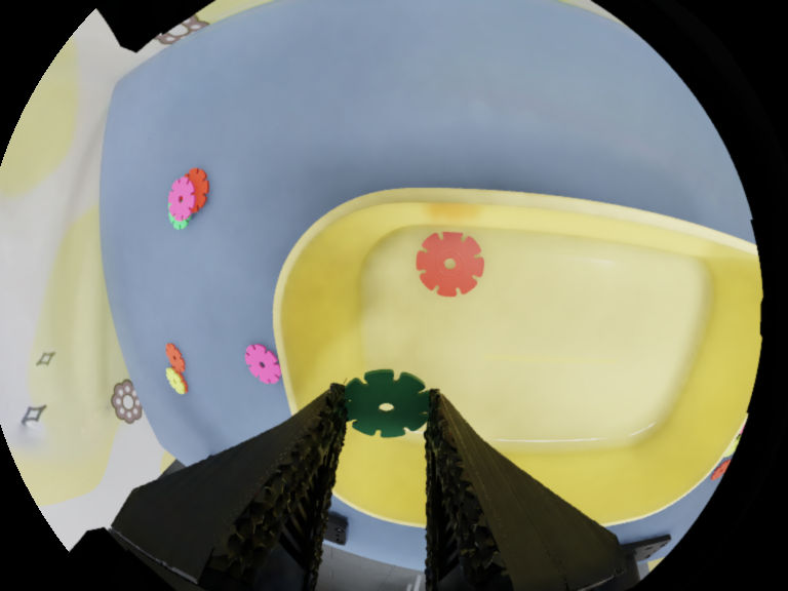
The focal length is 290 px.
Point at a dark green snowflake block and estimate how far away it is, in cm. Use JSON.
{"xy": [383, 380], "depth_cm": 9.0}
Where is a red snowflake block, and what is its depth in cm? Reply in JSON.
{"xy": [201, 175], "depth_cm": 15.7}
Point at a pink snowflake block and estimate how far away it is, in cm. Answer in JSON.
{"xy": [183, 214], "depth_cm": 16.4}
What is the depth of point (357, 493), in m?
0.132
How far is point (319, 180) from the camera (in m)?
0.143
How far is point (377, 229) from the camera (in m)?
0.115
